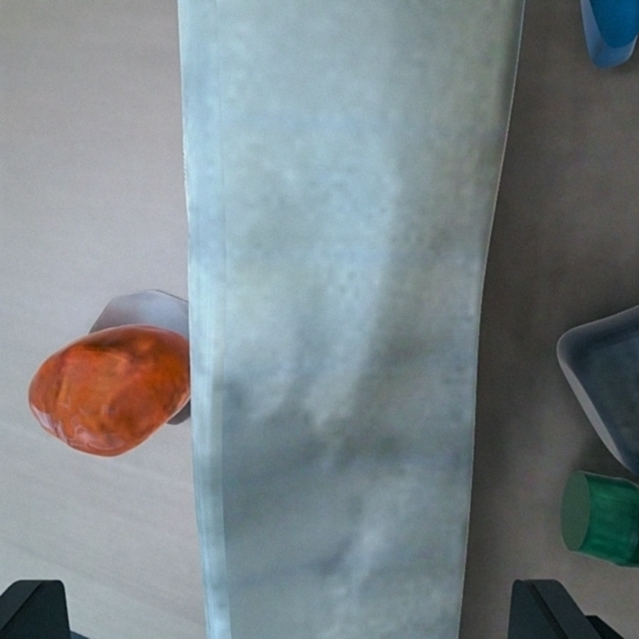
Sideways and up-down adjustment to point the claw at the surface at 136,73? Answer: left 9 cm, up 16 cm
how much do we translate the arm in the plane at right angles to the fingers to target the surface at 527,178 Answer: right 10 cm, up 10 cm
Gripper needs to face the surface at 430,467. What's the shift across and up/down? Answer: right 4 cm, up 1 cm
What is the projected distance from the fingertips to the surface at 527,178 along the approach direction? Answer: 11 cm
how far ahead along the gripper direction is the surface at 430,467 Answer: 3 cm
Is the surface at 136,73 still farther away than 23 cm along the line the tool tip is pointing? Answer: nope
